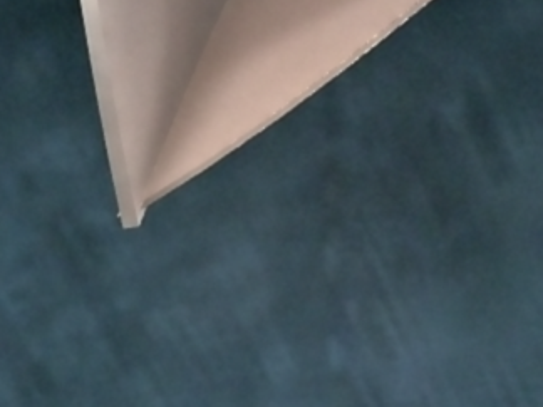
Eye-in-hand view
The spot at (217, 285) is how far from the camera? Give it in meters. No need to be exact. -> 0.20 m
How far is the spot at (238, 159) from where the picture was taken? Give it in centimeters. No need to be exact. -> 20 cm
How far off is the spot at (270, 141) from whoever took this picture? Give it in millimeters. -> 195 mm
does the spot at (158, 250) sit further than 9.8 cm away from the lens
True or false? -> true
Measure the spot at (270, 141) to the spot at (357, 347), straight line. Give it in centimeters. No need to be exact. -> 3 cm
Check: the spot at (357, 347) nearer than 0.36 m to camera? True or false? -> true
